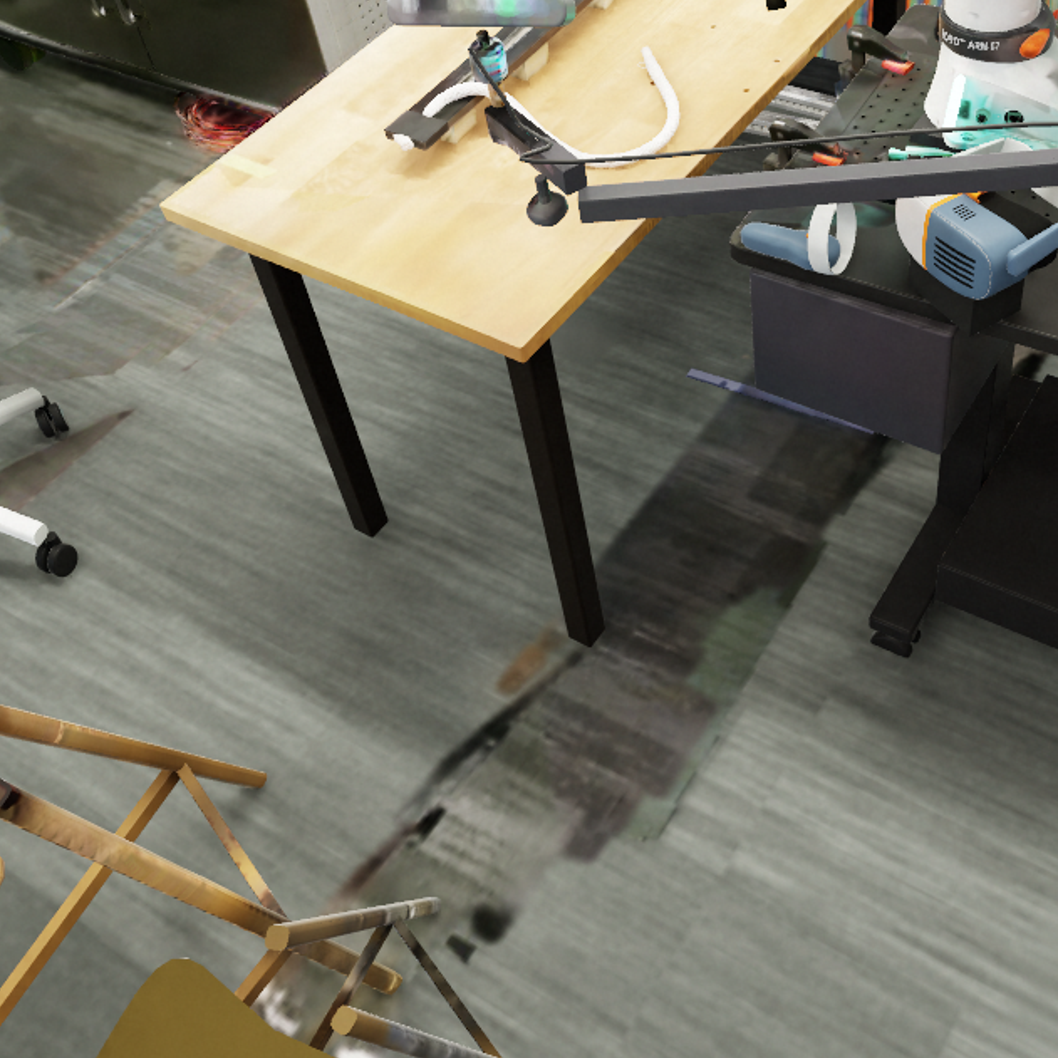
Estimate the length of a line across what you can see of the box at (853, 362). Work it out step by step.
Actual size ~ 29.1 cm
Edge pixels: (752, 333), (975, 398)
Size in pixels = sqrt((975 - 752)**2 + (398 - 333)**2) = 232 px
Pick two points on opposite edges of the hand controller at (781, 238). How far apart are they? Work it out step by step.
Actual size ~ 13.4 cm
Edge pixels: (741, 238), (855, 238)
Size in pixels = 855 - 741 = 114 px
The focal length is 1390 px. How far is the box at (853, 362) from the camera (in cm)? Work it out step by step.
Depth = focal length * actual size / size in pixels = 1390 * 29.1 / 232 = 174.3 cm
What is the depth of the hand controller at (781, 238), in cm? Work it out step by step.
Depth = focal length * actual size / size in pixels = 1390 * 13.4 / 114 = 163.4 cm
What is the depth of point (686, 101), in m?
1.899
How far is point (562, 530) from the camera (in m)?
1.966
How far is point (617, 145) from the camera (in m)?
1.844
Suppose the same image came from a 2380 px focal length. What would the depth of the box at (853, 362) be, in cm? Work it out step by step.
Depth = focal length * actual size / size in pixels = 2380 * 29.1 / 232 = 298.5 cm
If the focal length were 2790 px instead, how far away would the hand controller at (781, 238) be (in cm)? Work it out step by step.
Depth = focal length * actual size / size in pixels = 2790 * 13.4 / 114 = 327.9 cm
